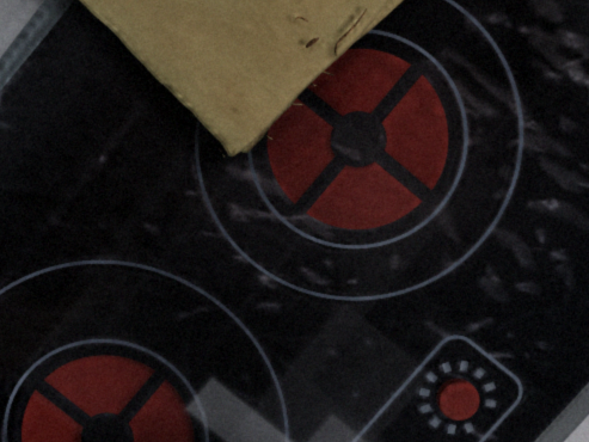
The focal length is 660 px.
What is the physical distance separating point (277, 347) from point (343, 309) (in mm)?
22

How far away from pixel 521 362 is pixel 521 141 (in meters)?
0.063

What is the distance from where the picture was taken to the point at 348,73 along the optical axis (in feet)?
0.610

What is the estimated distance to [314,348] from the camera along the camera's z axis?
193mm

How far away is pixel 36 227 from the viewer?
18.6 centimetres

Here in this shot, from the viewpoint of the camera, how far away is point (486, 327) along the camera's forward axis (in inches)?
7.66

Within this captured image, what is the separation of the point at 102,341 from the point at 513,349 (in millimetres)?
119

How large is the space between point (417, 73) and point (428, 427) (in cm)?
10.2

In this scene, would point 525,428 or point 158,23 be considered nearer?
point 158,23

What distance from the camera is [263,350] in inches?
7.57

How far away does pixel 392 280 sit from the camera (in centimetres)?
19.2

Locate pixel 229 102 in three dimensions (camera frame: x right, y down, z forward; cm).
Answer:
(-1.7, -3.2, 17.6)

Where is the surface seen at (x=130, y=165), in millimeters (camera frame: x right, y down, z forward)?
(-46, -16, 186)

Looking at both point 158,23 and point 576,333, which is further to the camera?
point 576,333

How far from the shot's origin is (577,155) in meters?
0.191

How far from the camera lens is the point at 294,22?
176 millimetres

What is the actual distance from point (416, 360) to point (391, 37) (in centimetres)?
9.2

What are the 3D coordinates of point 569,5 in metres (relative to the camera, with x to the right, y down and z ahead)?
(0.075, -0.059, 0.187)

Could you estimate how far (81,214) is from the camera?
0.186 metres

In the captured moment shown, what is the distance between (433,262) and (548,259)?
33 millimetres
